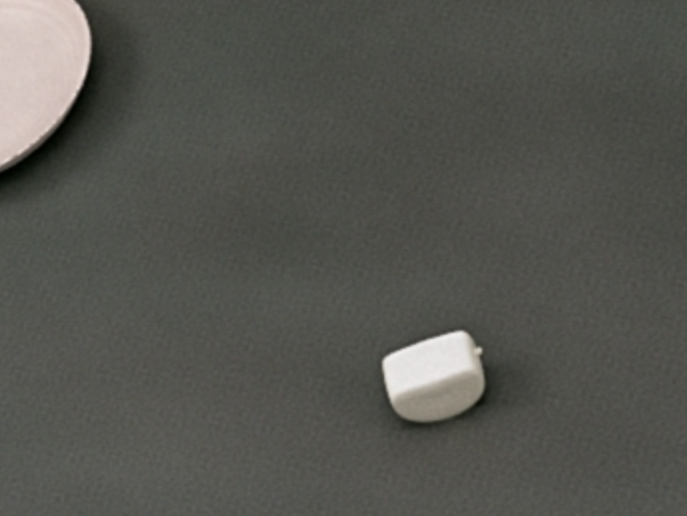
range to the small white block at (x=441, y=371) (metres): 2.19
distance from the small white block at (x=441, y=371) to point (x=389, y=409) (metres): 0.06
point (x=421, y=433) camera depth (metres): 2.21
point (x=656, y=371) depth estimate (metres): 2.18
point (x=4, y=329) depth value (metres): 2.38
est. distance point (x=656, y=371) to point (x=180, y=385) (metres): 0.33
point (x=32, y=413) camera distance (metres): 2.33
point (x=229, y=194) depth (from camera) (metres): 2.39
